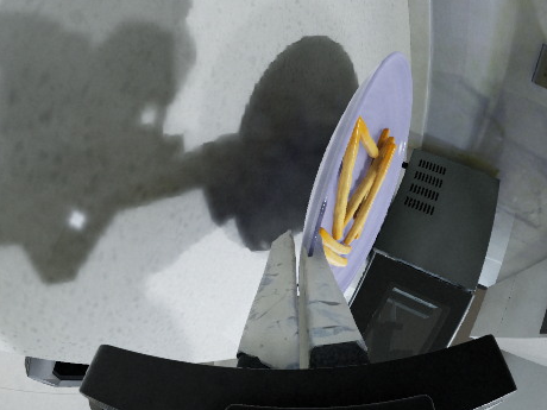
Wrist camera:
Guess how far point x=253, y=237 is from the lens.
a) 0.367 m
b) 0.186 m
Answer: b)
Straight-line distance, point x=458, y=246 to the french fry at x=345, y=185?
a) 0.498 m
b) 1.009 m
Answer: a)
Not the pixel distance, the real one: how far is point x=310, y=119 from point x=300, y=0?
a) 0.092 m
b) 0.023 m
c) 0.046 m
Answer: a)
Compared with point x=310, y=119, is point x=402, y=69 farther from the camera?
a) Yes
b) No
Answer: b)
